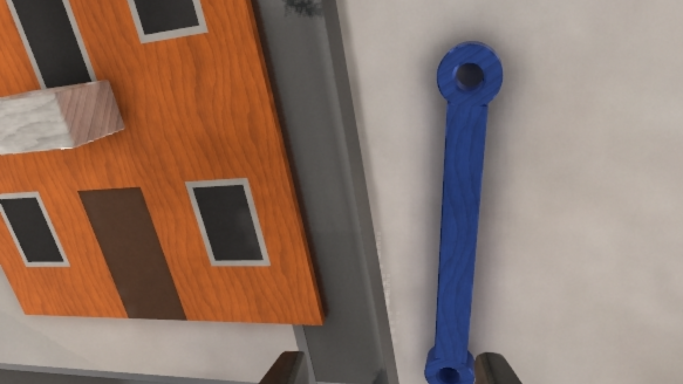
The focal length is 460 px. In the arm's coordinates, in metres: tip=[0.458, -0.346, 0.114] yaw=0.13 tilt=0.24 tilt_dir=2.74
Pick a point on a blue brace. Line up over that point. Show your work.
Blue brace: pixel (457, 296)
Going straight down, the gripper lands at: (440, 191)
Offset right in the image: about 0.010 m
Offset up in the image: about -0.041 m
Image right, in the arm's axes = (cos(yaw), sin(yaw)) = (cos(0.13), sin(0.13)) = (0.992, 0.130)
Image up, in the arm's axes = (-sin(yaw), cos(yaw)) = (-0.130, 0.992)
Move = offset right * image right + offset up * image up = 0.010 * (0.992, 0.130) + (-0.041) * (-0.130, 0.992) = (0.015, -0.039) m
Target = tip + move = (0.458, -0.346) + (0.015, -0.039) = (0.473, -0.385) m
Distance to move = sqrt(0.015^2 + (-0.039)^2) = 0.042 m
Lined up before the move (within 0.02 m)? 0.042 >= 0.02, so no
